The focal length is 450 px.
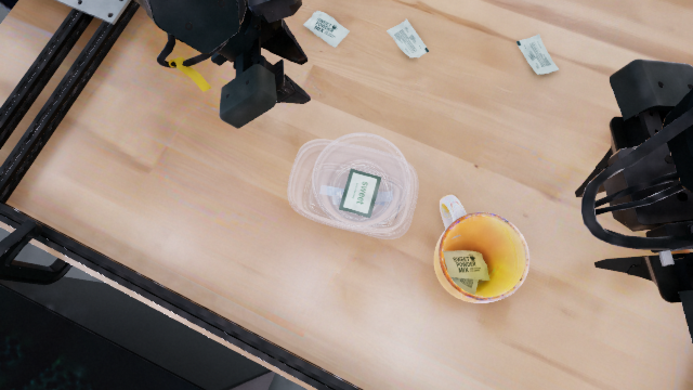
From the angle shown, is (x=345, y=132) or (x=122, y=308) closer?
(x=345, y=132)

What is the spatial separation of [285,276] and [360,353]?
0.412ft

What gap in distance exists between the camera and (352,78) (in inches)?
24.36

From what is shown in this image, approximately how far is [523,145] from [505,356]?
10.19 inches

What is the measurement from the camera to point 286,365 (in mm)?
500

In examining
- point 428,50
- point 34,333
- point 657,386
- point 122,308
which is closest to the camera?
point 657,386

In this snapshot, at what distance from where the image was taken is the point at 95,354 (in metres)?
0.81

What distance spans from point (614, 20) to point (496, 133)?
0.24 metres

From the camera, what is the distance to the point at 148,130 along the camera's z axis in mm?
615

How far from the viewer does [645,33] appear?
61.1cm

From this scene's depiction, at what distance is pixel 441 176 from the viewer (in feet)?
1.88

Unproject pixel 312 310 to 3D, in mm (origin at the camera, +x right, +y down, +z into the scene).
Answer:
(-40, 137, 535)

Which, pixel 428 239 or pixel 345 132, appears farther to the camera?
pixel 345 132

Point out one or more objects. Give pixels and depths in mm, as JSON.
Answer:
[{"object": "round clear plastic tub", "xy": [351, 147], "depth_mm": 523}, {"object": "white sweetener packet", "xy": [408, 48], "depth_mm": 623}]

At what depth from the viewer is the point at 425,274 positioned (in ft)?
1.77

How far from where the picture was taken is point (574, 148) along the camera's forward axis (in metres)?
0.57

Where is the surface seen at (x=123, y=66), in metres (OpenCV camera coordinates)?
(-0.318, -0.184, 0.647)

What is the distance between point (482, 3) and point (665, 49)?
9.76 inches
